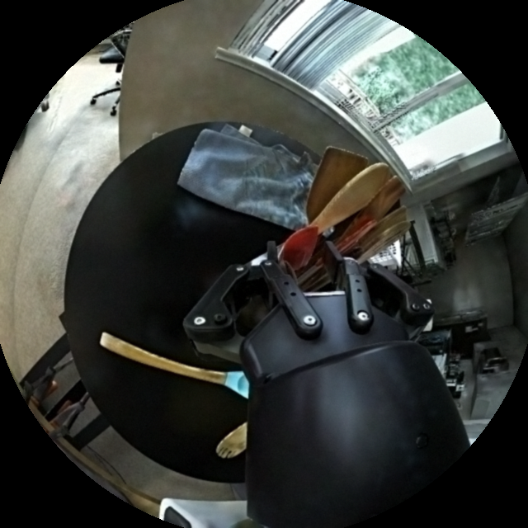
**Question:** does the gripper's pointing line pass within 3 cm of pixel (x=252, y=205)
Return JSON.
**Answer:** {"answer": false}

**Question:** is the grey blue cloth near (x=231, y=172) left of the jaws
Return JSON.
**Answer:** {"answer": true}

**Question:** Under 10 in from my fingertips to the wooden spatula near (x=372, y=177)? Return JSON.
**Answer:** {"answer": true}

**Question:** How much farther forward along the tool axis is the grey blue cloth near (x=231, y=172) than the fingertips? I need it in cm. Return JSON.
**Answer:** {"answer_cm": 27.3}

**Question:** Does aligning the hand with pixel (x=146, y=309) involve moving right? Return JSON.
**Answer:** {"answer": false}

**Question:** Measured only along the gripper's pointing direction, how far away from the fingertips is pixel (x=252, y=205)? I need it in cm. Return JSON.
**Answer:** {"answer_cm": 24.0}

